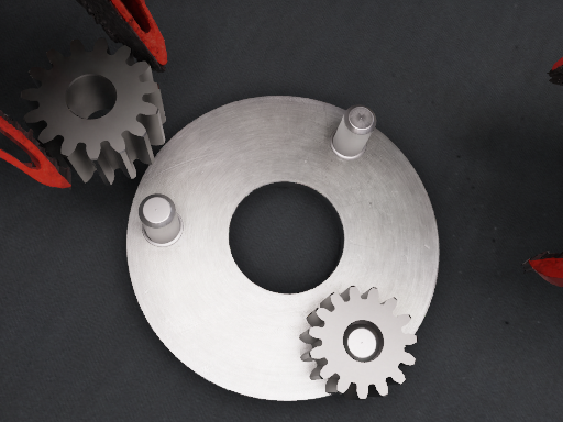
distance from camera to the silver carrier plate at x=196, y=309:
24 centimetres
the silver gear at x=131, y=128 depth value:
18 centimetres
lens-to-point at x=443, y=352 distance:
25 centimetres
distance the silver gear at x=131, y=128 to the point at x=85, y=295:
10 centimetres
estimated 3D distance, the point at x=58, y=365 to the point at x=165, y=395:
4 centimetres
range the point at x=443, y=352 to the silver carrier plate at x=196, y=309:
11 centimetres
distance between the point at x=296, y=242 and the point at x=539, y=288:
11 centimetres
